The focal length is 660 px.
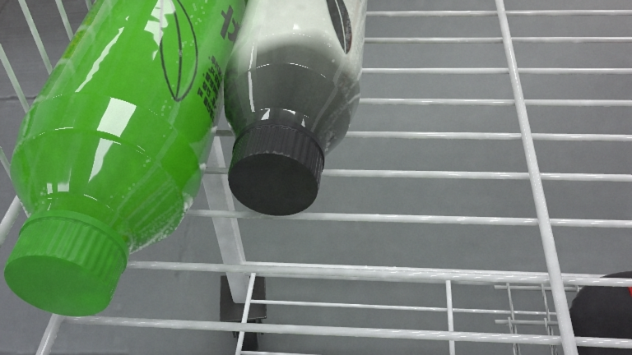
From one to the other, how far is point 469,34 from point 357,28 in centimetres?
74.6

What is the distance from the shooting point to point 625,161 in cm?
76.6

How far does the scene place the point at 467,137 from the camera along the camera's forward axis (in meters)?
0.27

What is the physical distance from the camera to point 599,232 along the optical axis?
696mm

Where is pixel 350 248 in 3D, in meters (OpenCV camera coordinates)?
(0.037, 0.076, 0.700)

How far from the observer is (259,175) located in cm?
21.6

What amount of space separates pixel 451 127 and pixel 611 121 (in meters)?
0.20

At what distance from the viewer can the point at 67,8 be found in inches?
42.76

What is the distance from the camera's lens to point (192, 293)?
67.1 centimetres

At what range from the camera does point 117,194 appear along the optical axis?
7.72 inches

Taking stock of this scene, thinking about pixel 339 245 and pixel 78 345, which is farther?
pixel 339 245

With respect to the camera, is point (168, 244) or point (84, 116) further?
point (168, 244)

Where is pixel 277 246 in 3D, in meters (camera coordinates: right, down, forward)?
(-0.041, 0.074, 0.708)

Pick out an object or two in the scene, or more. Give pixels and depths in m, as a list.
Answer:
- white rack [241, 297]: 0.583 m

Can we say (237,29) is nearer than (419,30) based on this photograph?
Yes

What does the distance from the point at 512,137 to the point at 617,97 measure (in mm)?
657

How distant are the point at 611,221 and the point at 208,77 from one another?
154 mm

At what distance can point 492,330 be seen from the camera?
2.038 feet
